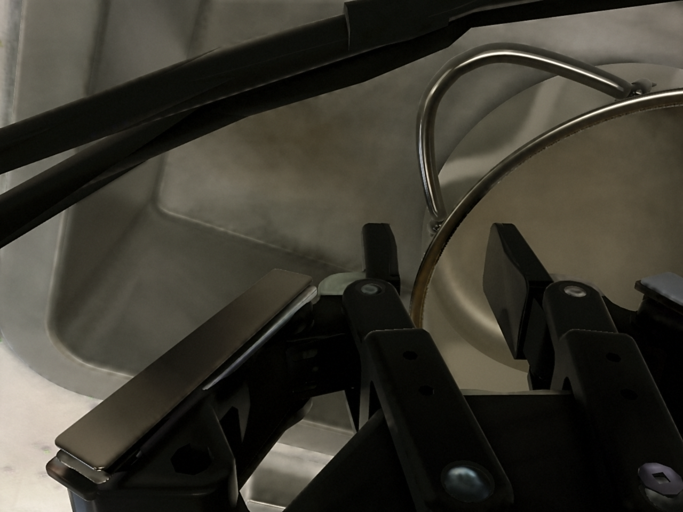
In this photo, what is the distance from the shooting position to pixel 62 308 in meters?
0.159

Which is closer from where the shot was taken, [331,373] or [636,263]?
[331,373]

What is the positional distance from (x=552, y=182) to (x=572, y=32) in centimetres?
4.9

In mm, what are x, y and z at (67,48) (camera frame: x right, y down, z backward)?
(-52, -40, -114)

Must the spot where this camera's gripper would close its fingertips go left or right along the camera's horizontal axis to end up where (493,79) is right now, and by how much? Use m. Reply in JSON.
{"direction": "right", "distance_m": 0.020}

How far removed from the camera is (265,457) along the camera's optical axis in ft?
0.620

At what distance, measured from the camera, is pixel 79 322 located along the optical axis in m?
0.168

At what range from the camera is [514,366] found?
230 millimetres

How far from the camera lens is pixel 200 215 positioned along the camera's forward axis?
0.711ft

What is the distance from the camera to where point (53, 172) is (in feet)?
0.201

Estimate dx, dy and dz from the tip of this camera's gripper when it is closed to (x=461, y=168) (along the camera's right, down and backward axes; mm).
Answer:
(7, -24, -1)

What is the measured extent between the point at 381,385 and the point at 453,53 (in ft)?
0.407

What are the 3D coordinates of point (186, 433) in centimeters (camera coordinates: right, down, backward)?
(-2.3, 2.6, -8.7)

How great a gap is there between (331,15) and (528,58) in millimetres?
67

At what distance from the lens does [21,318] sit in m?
0.154

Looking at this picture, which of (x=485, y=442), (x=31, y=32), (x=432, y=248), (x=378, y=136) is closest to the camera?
(x=485, y=442)

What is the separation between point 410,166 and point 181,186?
0.264ft

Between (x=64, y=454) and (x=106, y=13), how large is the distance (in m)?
0.079

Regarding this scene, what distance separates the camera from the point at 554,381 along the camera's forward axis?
0.113m

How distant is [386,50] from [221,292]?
15.0cm

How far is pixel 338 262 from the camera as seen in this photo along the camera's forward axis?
0.230 meters

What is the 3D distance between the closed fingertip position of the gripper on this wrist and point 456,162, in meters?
0.030

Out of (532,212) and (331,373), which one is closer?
(331,373)

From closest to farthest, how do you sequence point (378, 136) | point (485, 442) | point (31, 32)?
1. point (485, 442)
2. point (31, 32)
3. point (378, 136)

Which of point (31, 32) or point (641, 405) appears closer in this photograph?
point (641, 405)

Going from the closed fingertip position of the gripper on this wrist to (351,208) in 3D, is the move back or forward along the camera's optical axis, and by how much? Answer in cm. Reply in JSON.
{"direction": "forward", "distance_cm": 4.2}

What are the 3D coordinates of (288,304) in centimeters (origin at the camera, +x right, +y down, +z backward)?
(-1.0, 1.0, -11.8)
